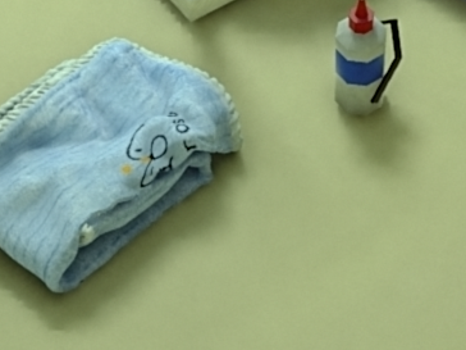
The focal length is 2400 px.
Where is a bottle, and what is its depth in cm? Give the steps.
Location: (360, 71)
Endpoints: (335, 55), (401, 56)
Size in the image = sqrt((401 - 335)^2 + (56 - 55)^2) = 66 px
Actual size: about 4.4 cm
Depth = focal length * actual size / size in the image = 2400 * 4.4 / 66 = 160.0 cm
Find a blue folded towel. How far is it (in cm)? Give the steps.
Location: (112, 162)
Endpoints: (35, 80), (148, 225)
Size in the image = sqrt((148 - 35)^2 + (225 - 80)^2) = 184 px
Actual size: about 12.2 cm
Depth = focal length * actual size / size in the image = 2400 * 12.2 / 184 = 159.1 cm
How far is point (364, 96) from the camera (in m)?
1.596
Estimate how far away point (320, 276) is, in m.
1.517
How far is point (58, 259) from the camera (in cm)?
147.9
